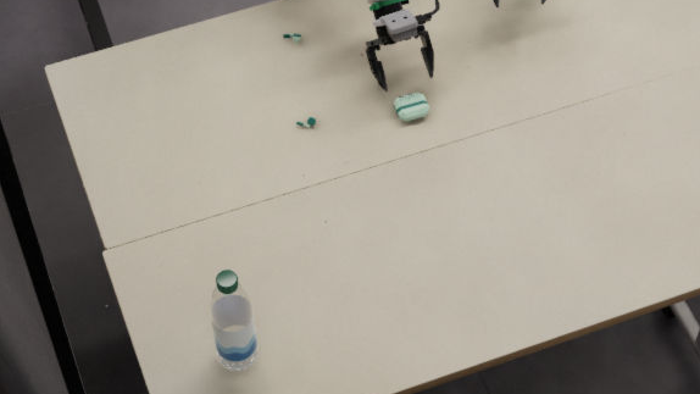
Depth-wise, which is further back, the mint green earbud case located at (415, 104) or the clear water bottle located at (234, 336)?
The mint green earbud case

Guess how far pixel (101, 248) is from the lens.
About 11.2 ft

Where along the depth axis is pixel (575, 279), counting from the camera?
About 8.0 ft

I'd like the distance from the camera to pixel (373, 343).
About 7.9 ft

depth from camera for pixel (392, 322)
About 7.9 ft

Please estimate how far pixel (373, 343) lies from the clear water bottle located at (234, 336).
About 0.8 ft

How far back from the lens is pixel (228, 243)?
About 8.2 ft

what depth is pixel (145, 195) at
About 8.4 ft

